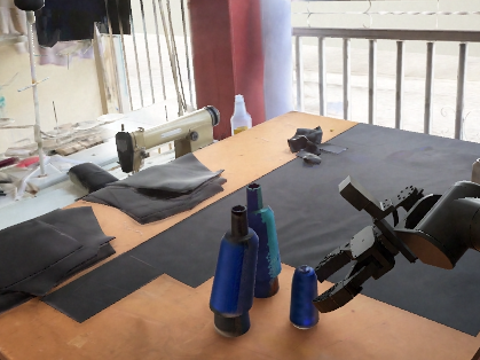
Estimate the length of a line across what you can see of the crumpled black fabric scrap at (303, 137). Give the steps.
True span ~ 13.0 cm
Opposite edges: (287, 144), (321, 131)
Span in the image = sqrt((321 - 287)**2 + (144 - 131)**2) = 36 px
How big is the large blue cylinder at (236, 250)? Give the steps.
True span ~ 24.3 cm
Opposite edges: (227, 336), (241, 205)
Span in the image = sqrt((241 - 227)**2 + (336 - 205)**2) = 132 px
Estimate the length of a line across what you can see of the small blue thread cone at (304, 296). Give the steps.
True span ~ 11.3 cm
Opposite edges: (304, 265), (304, 329)
Span in the image = 329 - 265 = 64 px
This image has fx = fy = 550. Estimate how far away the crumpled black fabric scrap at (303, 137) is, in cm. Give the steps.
Depth = focal length * true span / span in the image = 550 * 13.0 / 36 = 198.6 cm
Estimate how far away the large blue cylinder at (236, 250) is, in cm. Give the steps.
Depth = focal length * true span / span in the image = 550 * 24.3 / 132 = 101.2 cm
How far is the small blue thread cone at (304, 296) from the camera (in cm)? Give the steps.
Depth = focal length * true span / span in the image = 550 * 11.3 / 64 = 97.1 cm
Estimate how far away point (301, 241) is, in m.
1.294
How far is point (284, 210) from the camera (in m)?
1.451
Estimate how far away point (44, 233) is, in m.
1.400
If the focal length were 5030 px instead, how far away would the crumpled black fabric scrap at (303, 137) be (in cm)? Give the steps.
Depth = focal length * true span / span in the image = 5030 * 13.0 / 36 = 1816.4 cm
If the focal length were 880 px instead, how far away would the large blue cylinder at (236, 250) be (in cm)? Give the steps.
Depth = focal length * true span / span in the image = 880 * 24.3 / 132 = 162.0 cm
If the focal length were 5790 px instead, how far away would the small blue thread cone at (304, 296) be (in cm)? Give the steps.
Depth = focal length * true span / span in the image = 5790 * 11.3 / 64 = 1022.3 cm
